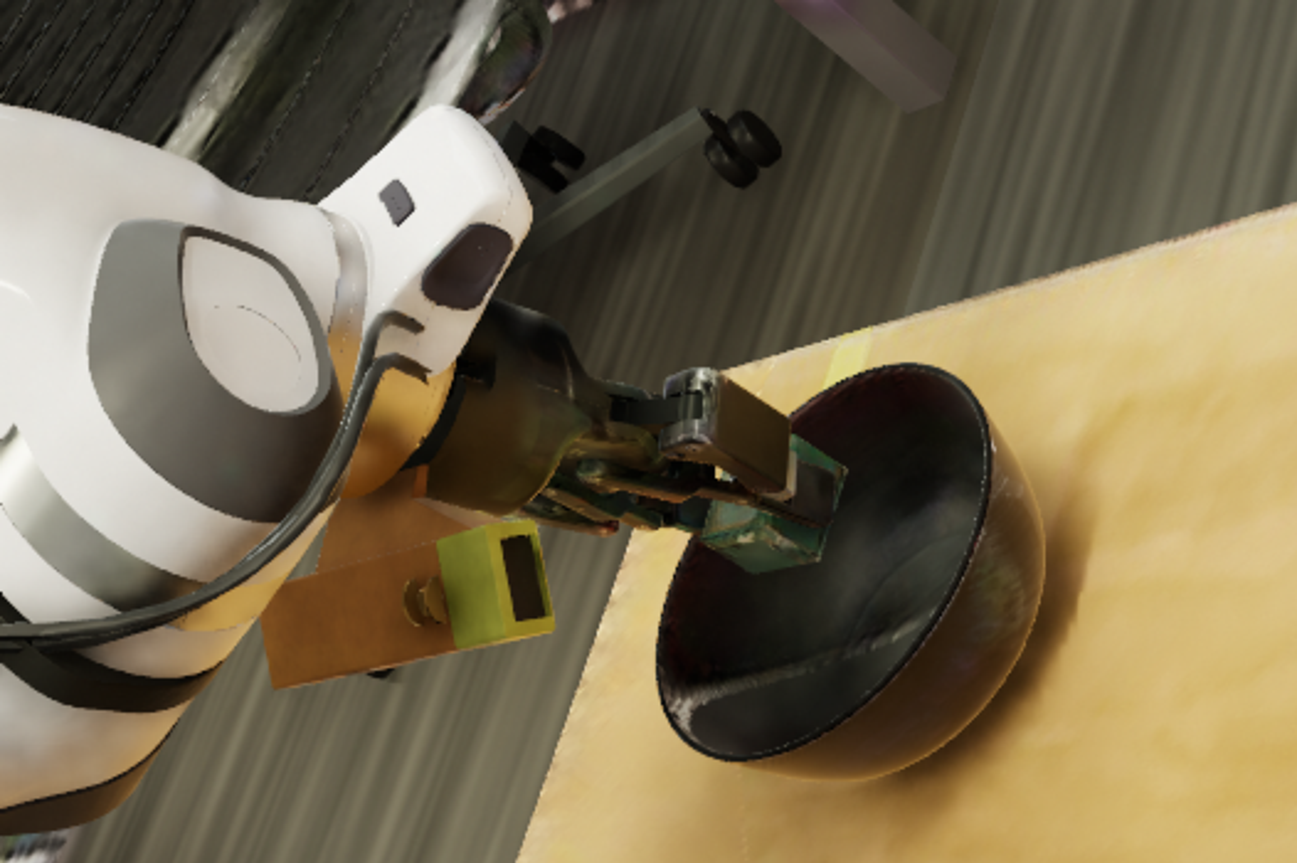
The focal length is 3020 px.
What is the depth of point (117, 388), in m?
0.837
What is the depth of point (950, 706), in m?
1.077
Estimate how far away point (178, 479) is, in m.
0.835
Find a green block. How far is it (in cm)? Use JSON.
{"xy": [792, 546], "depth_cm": 109.2}
